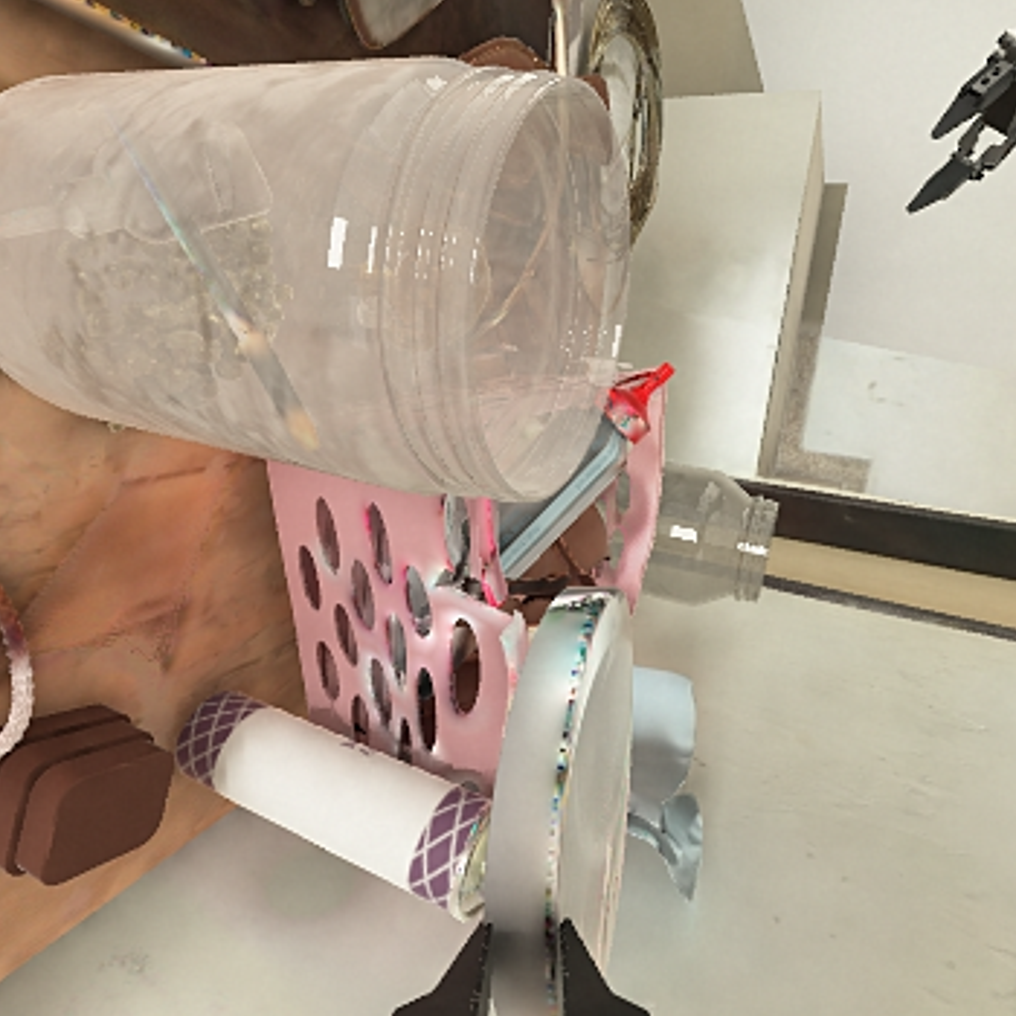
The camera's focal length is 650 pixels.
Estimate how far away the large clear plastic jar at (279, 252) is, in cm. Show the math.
Actual size: about 10.5 cm
Opposite edges: (254, 455), (303, 63)
Apparent size = sqrt((303 - 254)^2 + (455 - 63)^2) = 395 px
Depth = focal length * actual size / apparent size = 650 * 10.5 / 395 = 17.3 cm
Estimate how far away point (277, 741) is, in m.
0.317
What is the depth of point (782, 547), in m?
1.472
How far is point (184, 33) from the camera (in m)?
0.230
